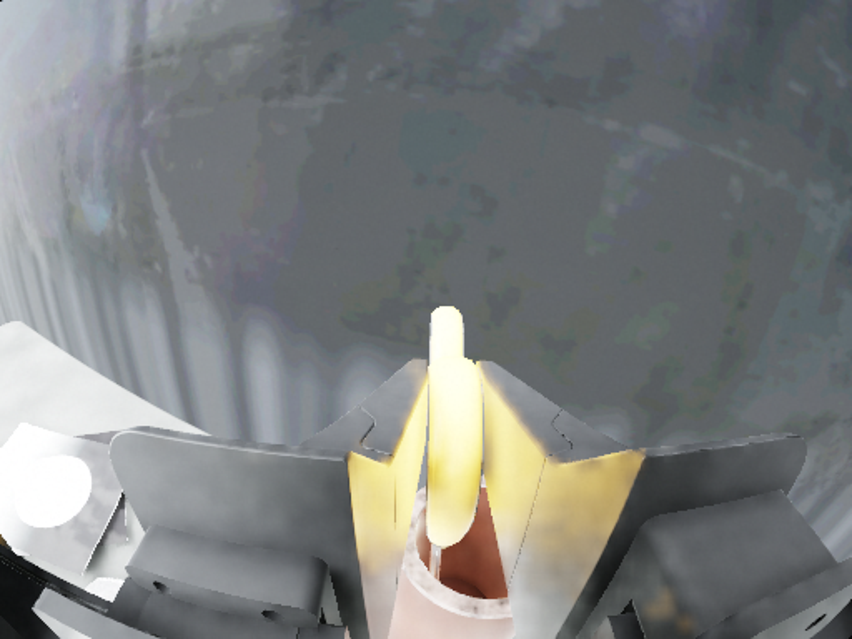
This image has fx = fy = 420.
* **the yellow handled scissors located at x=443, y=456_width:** 1.2 centimeters
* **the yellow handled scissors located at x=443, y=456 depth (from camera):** 8.6 centimeters
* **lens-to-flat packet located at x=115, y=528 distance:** 22.7 centimeters
